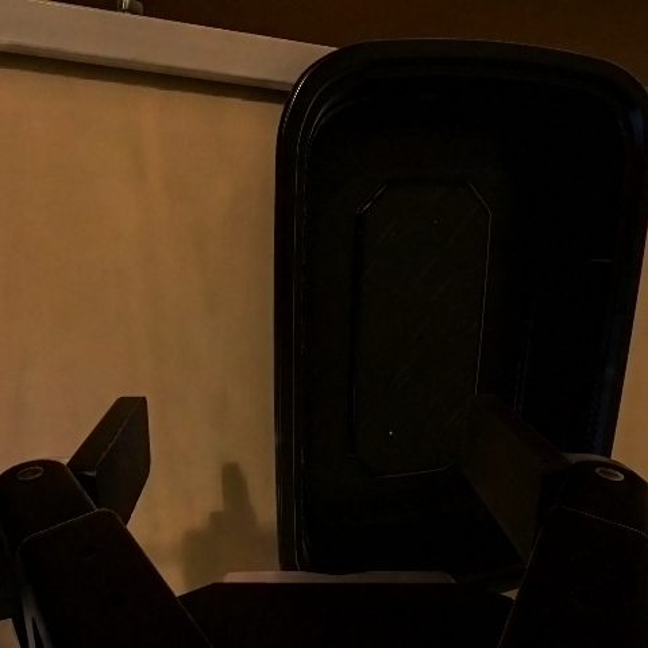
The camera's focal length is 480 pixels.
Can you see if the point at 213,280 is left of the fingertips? Yep
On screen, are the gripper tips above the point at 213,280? Nope.
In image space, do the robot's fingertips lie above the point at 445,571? Yep.
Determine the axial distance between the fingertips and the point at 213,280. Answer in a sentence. In the pointing direction, the distance still to close between the jaws and the point at 213,280 is 7.0 cm.
